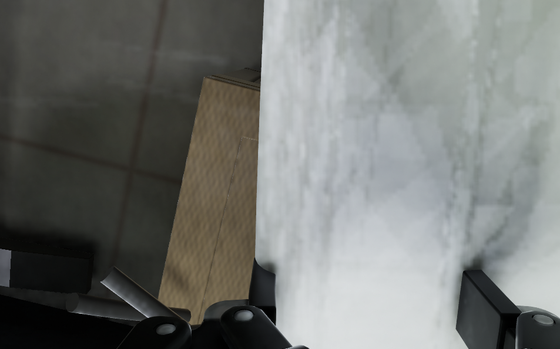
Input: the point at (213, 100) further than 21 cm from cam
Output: yes
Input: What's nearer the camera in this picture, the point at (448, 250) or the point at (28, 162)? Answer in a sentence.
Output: The point at (448, 250) is nearer the lens.
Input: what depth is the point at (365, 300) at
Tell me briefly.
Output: Roughly 14.6 cm.
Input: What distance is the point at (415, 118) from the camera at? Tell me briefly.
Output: About 13.4 cm.
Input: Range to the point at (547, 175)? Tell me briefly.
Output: Looks like 15.1 cm.
